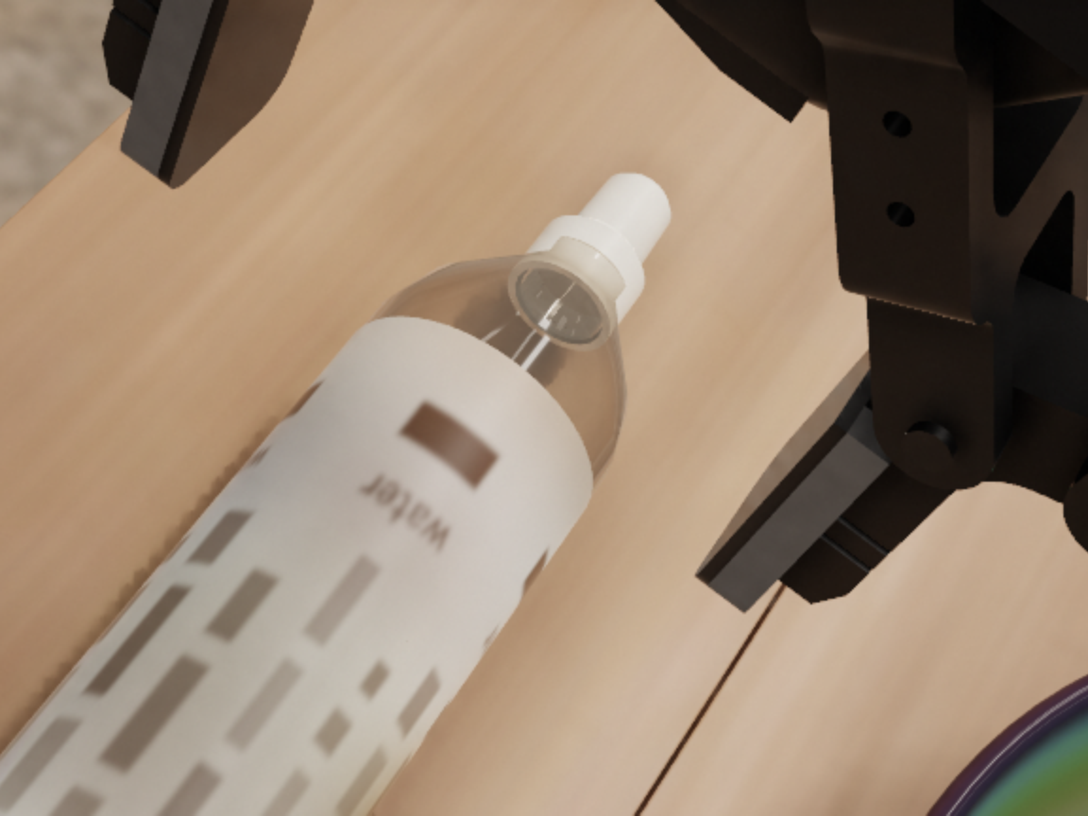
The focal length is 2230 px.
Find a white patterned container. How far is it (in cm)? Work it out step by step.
Location: (350, 560)
Edges: (223, 489), (460, 689)
Size in pixels = sqrt((460 - 223)**2 + (689 - 489)**2) = 310 px
Real size ~ 4.8 cm
Distance = focal length * real size / size in pixels = 2230 * 4.8 / 310 = 34.5 cm
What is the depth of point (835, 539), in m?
0.23
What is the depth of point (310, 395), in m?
0.36
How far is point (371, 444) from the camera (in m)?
0.34
